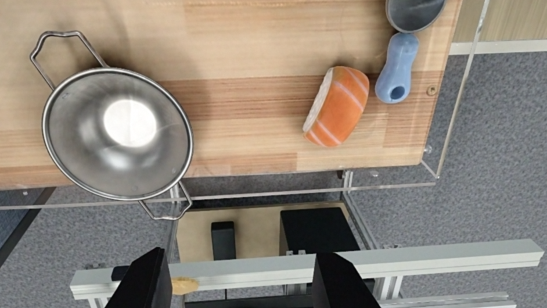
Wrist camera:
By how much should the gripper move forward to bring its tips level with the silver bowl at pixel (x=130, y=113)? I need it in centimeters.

15.0 centimeters more.

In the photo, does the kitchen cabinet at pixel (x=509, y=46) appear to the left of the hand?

no

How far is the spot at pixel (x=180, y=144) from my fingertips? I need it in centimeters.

Approximately 14.8 centimeters.

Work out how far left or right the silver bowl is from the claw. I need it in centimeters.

8.3 centimeters left, more or less.

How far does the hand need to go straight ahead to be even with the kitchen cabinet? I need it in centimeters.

Roughly 29.3 centimeters.

